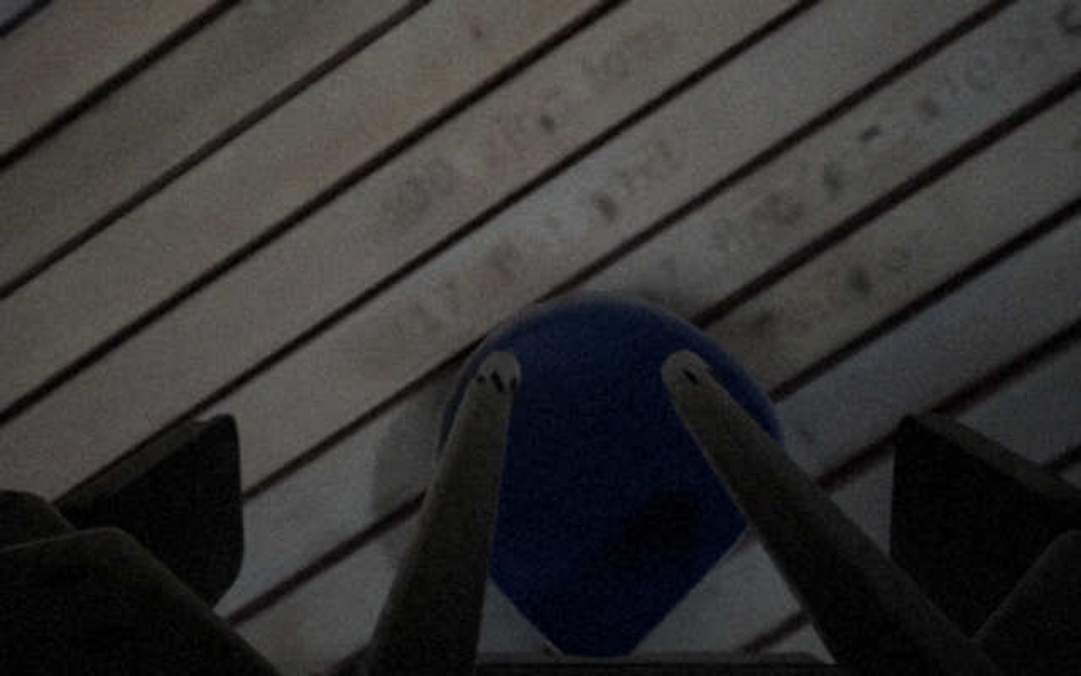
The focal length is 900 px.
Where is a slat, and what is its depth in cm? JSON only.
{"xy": [1046, 43], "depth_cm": 18.1}
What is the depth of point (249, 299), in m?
0.191
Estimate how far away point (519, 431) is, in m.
0.160
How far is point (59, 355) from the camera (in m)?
0.194
